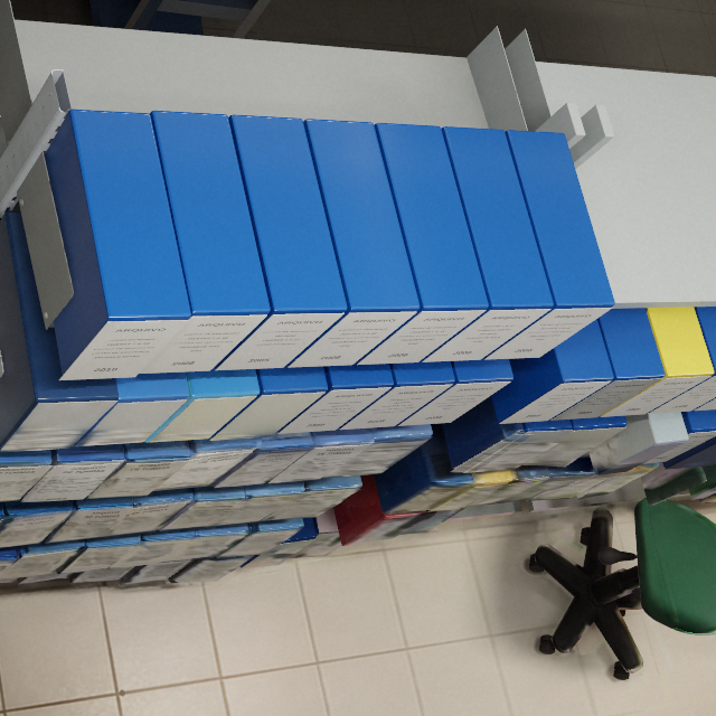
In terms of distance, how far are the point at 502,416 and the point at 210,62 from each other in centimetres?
96.7

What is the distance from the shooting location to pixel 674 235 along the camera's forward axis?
3192mm

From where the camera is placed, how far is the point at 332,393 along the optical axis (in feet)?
9.07

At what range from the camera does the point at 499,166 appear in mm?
2683

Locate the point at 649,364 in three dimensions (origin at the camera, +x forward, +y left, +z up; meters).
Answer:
(3.135, -0.603, -0.013)

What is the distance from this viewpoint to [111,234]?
7.388ft

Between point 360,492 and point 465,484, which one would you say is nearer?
point 465,484

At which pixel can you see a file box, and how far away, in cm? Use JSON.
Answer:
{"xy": [144, 406], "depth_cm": 259.0}

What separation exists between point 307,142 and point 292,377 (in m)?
0.45

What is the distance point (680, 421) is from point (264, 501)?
998 mm

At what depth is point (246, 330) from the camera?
238.5cm

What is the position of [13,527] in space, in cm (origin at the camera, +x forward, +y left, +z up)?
(315.8, 71.7, -35.3)

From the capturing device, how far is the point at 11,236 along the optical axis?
2.55 m

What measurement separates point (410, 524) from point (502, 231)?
5.060 ft

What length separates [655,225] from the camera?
3177mm

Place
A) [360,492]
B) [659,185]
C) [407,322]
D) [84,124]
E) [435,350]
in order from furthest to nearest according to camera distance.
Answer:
[360,492] > [659,185] > [435,350] > [407,322] > [84,124]

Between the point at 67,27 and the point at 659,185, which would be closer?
the point at 67,27

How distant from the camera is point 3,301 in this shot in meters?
2.59
